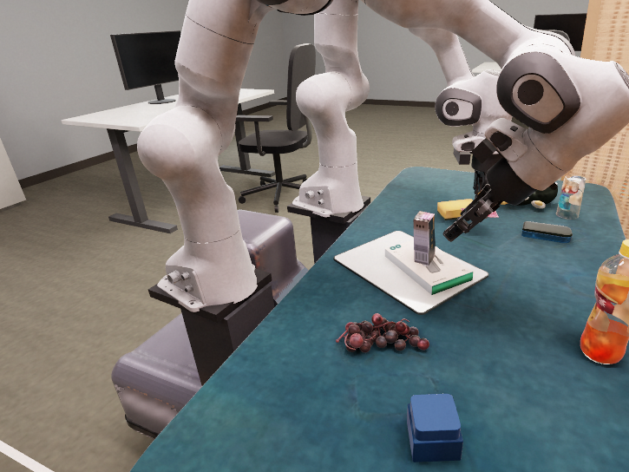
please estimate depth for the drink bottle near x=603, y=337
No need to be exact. About 65 centimeters.
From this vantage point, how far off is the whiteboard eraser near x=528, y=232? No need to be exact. About 106 centimeters.
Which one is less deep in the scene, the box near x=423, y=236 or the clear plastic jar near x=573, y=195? The box.
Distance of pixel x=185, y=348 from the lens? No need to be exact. About 135 centimeters.
